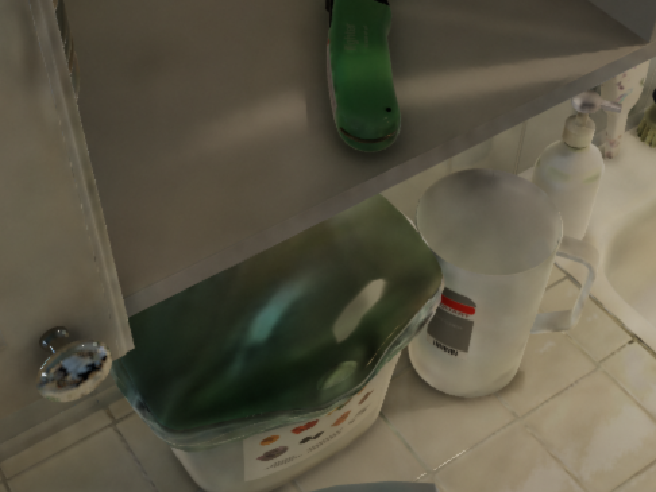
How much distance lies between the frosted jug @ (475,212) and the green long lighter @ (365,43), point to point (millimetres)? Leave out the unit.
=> 448
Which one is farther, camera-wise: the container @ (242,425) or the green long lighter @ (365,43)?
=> container
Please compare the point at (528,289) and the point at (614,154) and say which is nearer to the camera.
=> point at (528,289)
